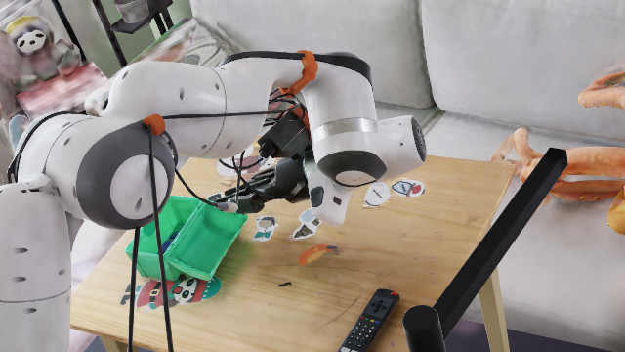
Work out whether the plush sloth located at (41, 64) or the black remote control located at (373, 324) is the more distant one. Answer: The plush sloth
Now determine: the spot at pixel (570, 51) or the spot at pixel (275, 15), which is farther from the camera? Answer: The spot at pixel (275, 15)
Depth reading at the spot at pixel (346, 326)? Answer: 4.1 ft
